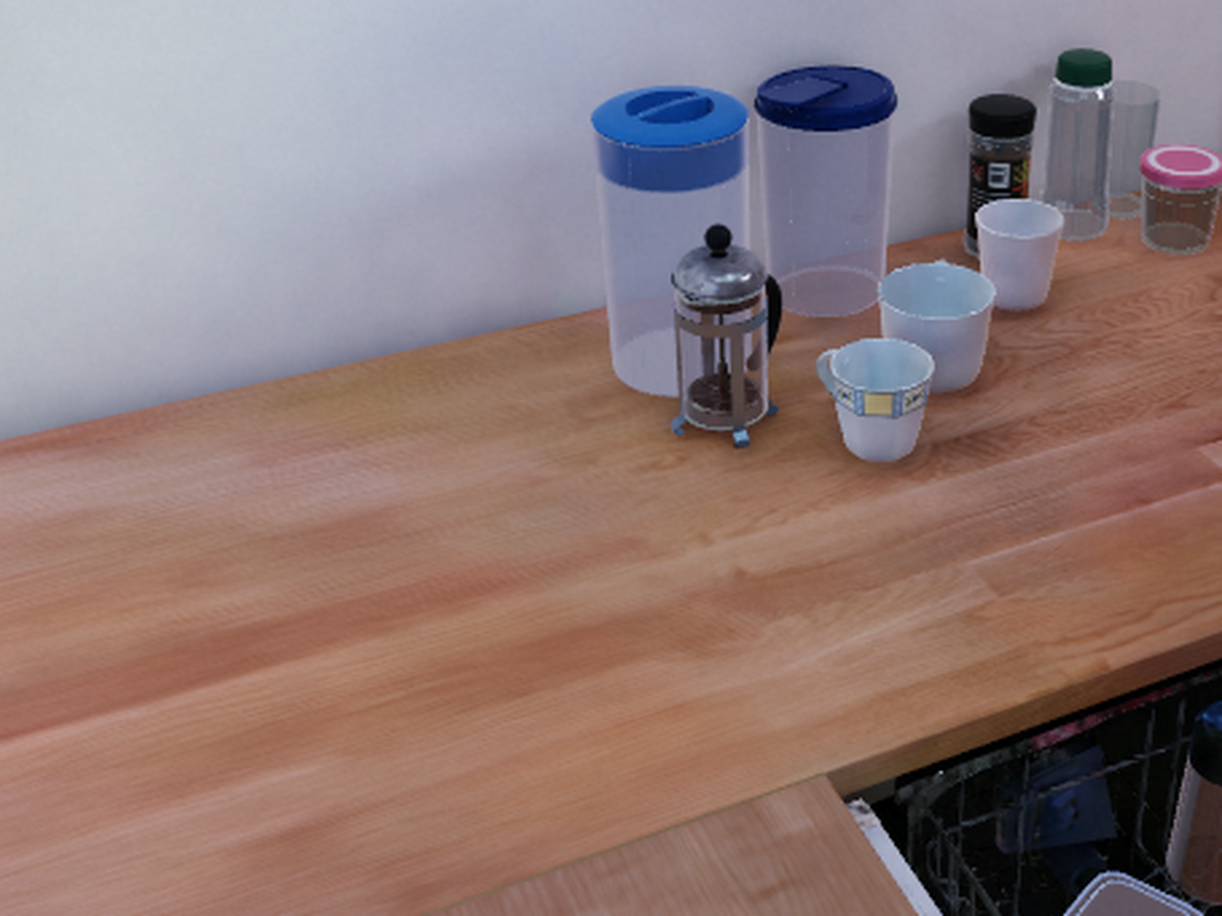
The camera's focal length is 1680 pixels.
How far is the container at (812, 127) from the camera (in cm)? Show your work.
Actual size ≈ 23.5 cm
Edges: (825, 64), (825, 316)
Size in the image = 316 - 64 = 252 px
Depth = focal length × actual size / size in the image = 1680 × 23.5 / 252 = 156.7 cm
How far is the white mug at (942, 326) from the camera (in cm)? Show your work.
Actual size ≈ 9.2 cm
Edges: (880, 326), (987, 326)
Size in the image = 987 - 880 = 107 px
Depth = focal length × actual size / size in the image = 1680 × 9.2 / 107 = 144.4 cm
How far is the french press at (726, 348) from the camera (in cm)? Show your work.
Actual size ≈ 17.2 cm
Edges: (726, 225), (726, 429)
Size in the image = 429 - 225 = 204 px
Depth = focal length × actual size / size in the image = 1680 × 17.2 / 204 = 141.6 cm
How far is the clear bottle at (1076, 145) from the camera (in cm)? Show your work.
Actual size ≈ 19.7 cm
Edges: (1072, 241), (1082, 48)
Size in the image = √((1082 - 1072)² + (241 - 48)²) = 193 px
Depth = focal length × actual size / size in the image = 1680 × 19.7 / 193 = 171.5 cm
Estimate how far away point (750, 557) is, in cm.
126.3
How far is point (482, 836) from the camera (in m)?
1.02
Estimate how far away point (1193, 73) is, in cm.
181.2
